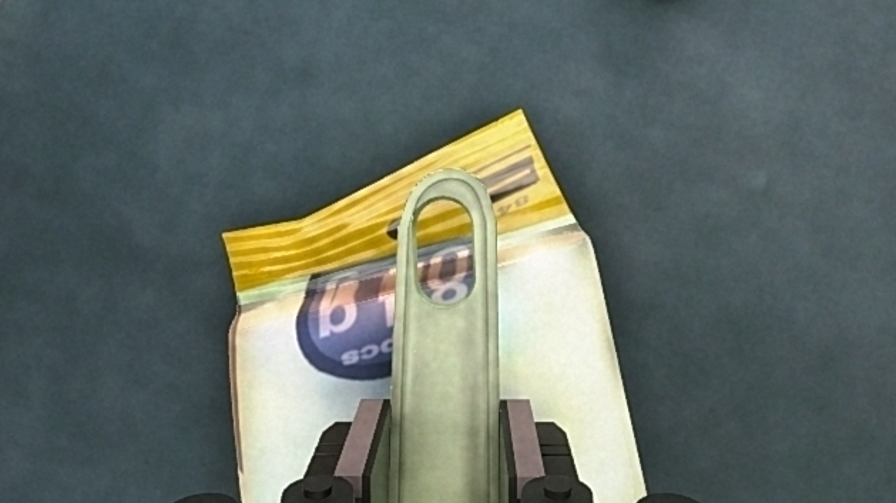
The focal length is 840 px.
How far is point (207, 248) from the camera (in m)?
0.242
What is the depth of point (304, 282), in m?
0.227
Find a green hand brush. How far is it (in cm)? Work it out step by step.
Location: (463, 473)
Edges: (392, 361), (498, 361)
Size in the image = 498 − 392 = 106 px
Real size ≈ 2.3 cm
Depth = focal length × real size / size in the image = 840 × 2.3 / 106 = 18.2 cm
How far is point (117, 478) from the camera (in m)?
0.234
